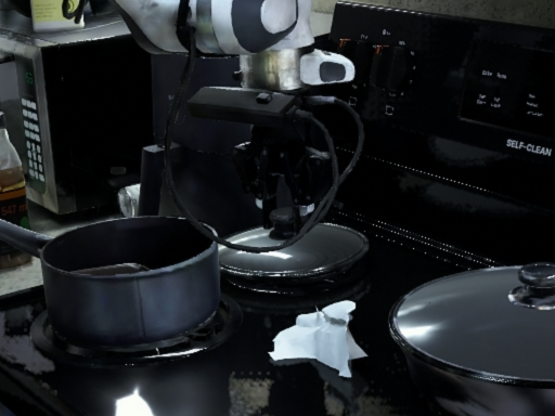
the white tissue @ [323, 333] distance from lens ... 1.28 meters
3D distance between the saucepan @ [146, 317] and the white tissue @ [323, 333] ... 0.18 meters
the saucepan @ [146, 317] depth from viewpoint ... 1.29 meters
